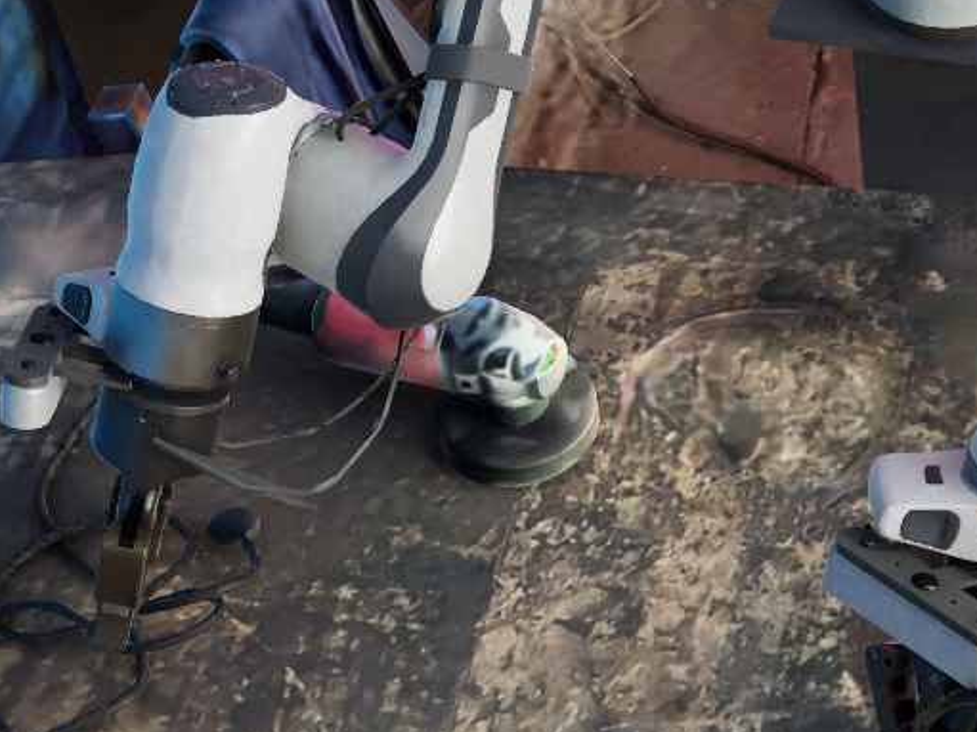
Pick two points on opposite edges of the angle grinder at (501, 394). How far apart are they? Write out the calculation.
Physical size ≈ 10.7 cm
Endpoints: (438, 434), (567, 354)
Size in pixels = √((567 - 438)² + (434 - 354)²) = 152 px
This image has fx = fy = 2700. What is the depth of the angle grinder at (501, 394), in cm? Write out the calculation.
Distance from the camera = focal length · physical size / size in pixels = 2700 · 10.7 / 152 = 190.1 cm
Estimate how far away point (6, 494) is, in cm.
190.6
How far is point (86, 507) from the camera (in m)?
1.885
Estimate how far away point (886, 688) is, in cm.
153.8
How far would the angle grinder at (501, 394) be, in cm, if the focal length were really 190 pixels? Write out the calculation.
Distance from the camera = focal length · physical size / size in pixels = 190 · 10.7 / 152 = 13.4 cm
